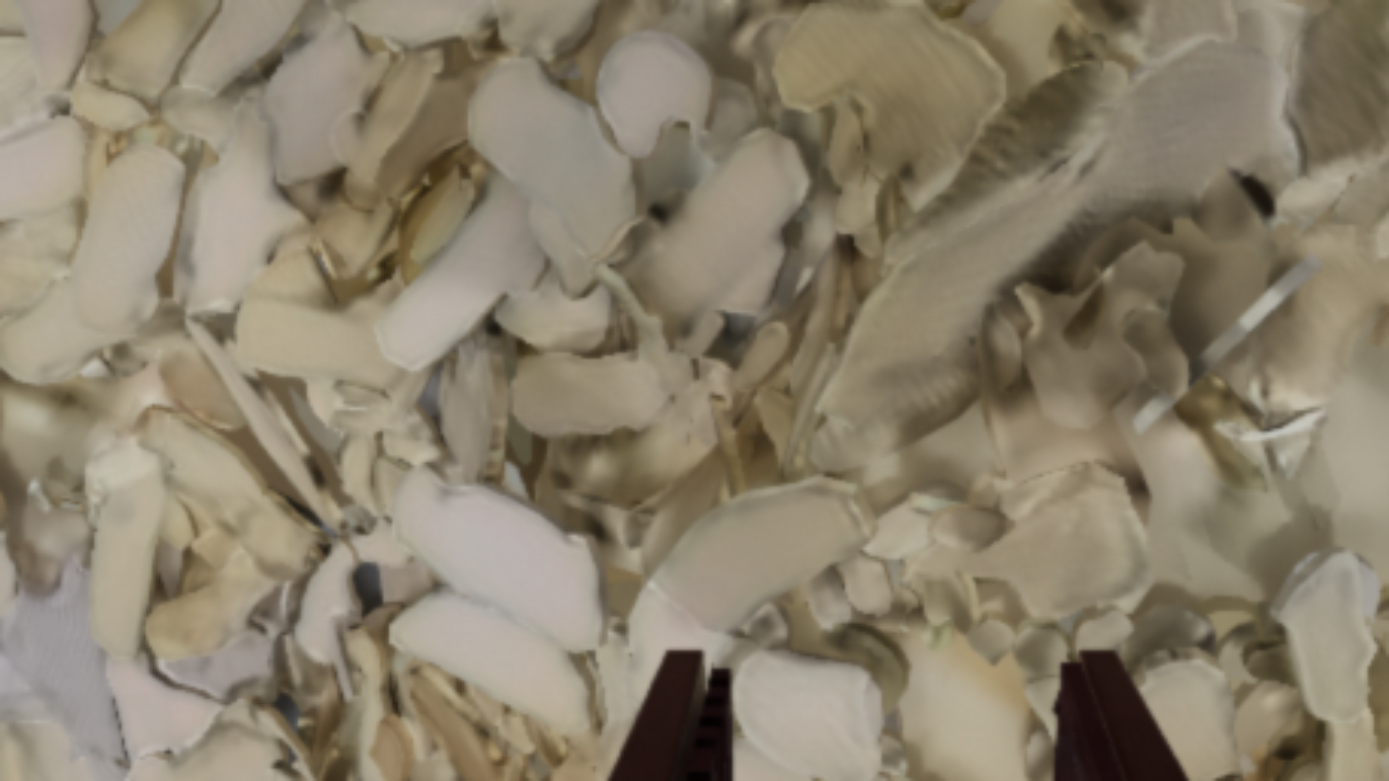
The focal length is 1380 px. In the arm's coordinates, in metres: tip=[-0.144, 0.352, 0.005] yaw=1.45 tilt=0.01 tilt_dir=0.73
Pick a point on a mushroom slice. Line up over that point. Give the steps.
Mushroom slice: pixel (1141, 323)
Where the gripper would land: (876, 526)
Offset right in the image: about 0.040 m
Offset up in the image: about 0.030 m
Image right, in the arm's axes = (cos(yaw), sin(yaw)) = (cos(1.45), sin(1.45)) = (0.121, 0.993)
Image up, in the arm's axes = (-sin(yaw), cos(yaw)) = (-0.993, 0.121)
Move = offset right * image right + offset up * image up = 0.040 * (0.121, 0.993) + 0.030 * (-0.993, 0.121) = (-0.025, 0.043) m
New position = tip + move = (-0.144, 0.352) + (-0.025, 0.043) = (-0.169, 0.395) m
Distance to move = sqrt((-0.025)^2 + 0.043^2) = 0.050 m
Already lined up (within 0.02 m)? 0.050 >= 0.02, so no
